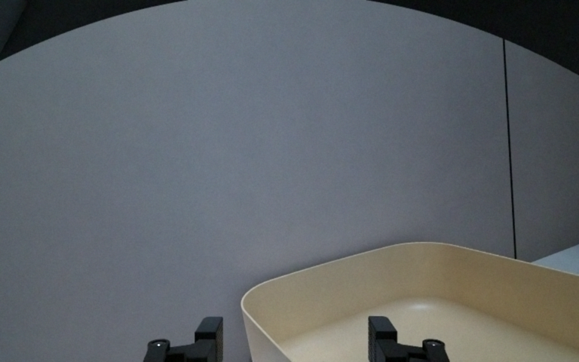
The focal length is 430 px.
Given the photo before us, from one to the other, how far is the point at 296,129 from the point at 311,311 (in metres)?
0.186

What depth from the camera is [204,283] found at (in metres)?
0.394

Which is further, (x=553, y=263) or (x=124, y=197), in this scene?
(x=553, y=263)

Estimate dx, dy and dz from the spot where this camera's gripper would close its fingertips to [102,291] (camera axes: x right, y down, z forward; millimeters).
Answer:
(-158, 27, 181)

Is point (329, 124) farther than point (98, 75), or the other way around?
point (329, 124)

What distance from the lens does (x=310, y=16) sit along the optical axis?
0.429 metres

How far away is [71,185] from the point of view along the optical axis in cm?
34.0

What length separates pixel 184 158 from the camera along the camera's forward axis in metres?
0.379

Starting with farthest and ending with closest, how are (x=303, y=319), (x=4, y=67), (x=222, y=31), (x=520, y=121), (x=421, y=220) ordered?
(x=520, y=121) > (x=421, y=220) > (x=303, y=319) > (x=222, y=31) > (x=4, y=67)

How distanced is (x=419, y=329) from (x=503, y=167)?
26.5cm

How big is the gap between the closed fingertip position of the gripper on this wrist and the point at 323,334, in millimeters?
281

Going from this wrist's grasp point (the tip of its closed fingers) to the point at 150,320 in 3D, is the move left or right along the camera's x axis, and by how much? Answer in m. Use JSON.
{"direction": "left", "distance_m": 0.124}

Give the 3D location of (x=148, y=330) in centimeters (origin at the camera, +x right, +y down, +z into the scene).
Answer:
(-12.3, 13.1, 37.3)

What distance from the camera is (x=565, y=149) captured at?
63.4 cm

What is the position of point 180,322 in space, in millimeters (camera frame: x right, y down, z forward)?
(-99, 128, 386)

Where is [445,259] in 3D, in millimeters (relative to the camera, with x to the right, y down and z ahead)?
(170, 85, 467)

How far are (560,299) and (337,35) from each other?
1.052 feet

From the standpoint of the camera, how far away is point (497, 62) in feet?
1.826

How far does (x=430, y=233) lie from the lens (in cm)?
51.9

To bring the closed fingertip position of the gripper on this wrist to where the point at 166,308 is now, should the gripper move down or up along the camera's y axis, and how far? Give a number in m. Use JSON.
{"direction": "down", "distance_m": 0.048}

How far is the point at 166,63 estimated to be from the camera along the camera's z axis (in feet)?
1.208

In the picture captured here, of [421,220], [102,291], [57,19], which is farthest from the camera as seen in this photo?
[421,220]

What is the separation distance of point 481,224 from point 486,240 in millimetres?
26

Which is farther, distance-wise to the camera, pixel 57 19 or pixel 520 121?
pixel 520 121

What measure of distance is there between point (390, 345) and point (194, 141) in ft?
0.905

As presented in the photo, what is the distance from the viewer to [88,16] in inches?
0.62

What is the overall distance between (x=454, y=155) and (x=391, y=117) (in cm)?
10.9
